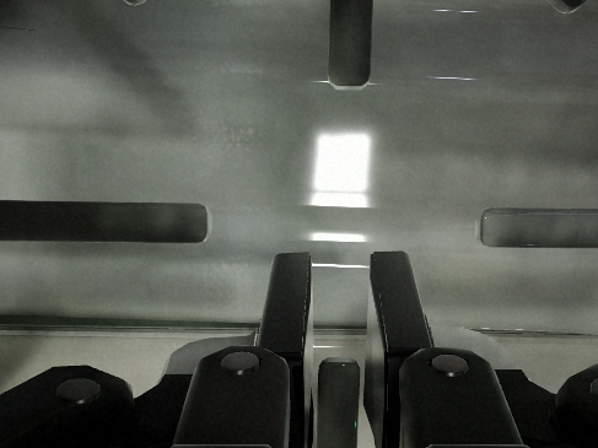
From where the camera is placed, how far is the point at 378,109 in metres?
0.20

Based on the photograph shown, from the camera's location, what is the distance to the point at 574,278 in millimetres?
209

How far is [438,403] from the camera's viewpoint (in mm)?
95

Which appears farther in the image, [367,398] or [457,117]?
[457,117]

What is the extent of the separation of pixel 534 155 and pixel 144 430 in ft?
0.43

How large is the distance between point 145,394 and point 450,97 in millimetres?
117

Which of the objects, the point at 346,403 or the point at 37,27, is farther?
the point at 37,27

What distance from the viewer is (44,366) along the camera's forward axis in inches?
8.56

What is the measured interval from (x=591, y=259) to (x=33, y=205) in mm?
135

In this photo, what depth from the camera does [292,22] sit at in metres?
0.20

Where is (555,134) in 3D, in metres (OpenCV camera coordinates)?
(0.061, -0.021, 0.201)

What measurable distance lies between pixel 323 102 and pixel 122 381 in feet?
0.37

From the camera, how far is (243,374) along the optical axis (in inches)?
4.04

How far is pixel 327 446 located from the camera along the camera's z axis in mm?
137

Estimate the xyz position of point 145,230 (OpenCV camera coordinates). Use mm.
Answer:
(-24, 1, 135)

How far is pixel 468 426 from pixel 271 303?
42 mm

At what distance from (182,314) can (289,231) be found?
1.36 inches

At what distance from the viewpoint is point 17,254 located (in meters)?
0.21

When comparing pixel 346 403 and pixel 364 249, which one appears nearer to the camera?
pixel 346 403

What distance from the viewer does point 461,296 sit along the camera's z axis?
0.695 feet

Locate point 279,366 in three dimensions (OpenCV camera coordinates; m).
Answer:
(-0.002, 0.017, 0.104)
